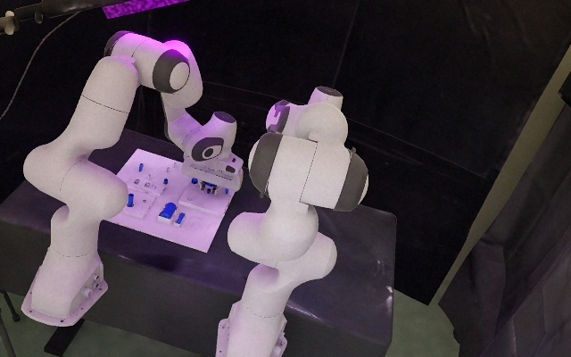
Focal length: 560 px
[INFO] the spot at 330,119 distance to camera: 40.3 in
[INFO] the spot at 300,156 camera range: 38.0 in
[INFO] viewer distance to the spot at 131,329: 68.3 in
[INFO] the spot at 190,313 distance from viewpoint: 65.0 in
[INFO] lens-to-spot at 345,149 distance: 39.9 in
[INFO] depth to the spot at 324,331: 62.5 in
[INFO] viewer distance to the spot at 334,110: 40.8 in
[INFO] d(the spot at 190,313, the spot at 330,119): 34.9 in
